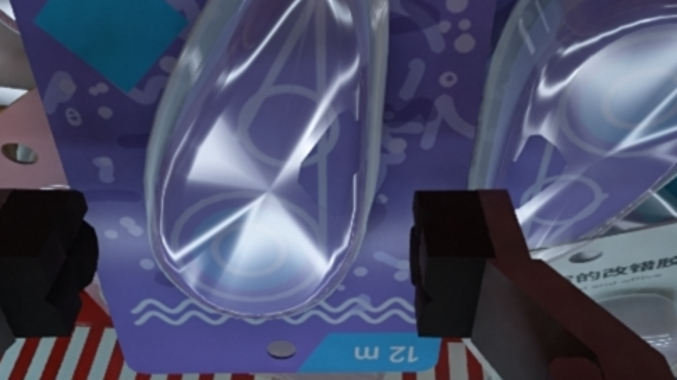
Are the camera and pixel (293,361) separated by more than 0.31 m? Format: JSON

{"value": false}

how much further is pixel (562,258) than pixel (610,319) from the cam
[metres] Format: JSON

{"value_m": 0.059}

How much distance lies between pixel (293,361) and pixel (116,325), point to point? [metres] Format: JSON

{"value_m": 0.042}

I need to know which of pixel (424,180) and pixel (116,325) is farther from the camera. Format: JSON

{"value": "pixel (116,325)"}

